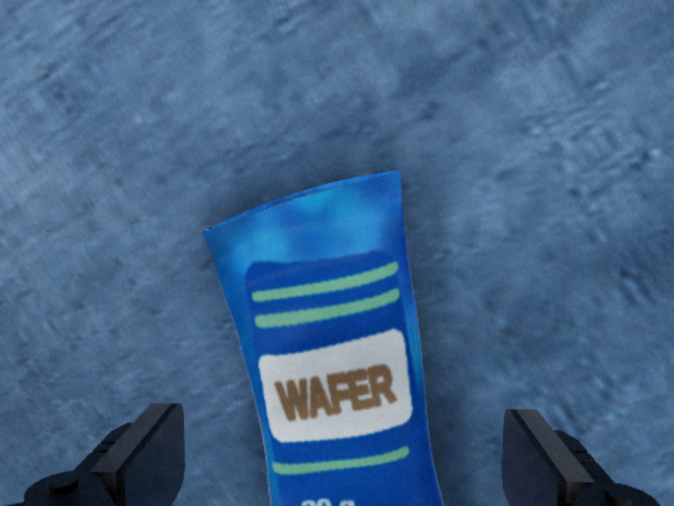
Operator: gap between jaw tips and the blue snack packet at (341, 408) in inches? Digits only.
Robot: 1.2
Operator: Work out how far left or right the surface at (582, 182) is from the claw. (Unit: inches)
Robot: 3.0 to the right
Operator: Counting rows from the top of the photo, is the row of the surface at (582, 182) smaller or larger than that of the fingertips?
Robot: smaller
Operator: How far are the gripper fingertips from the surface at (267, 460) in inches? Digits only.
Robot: 2.1
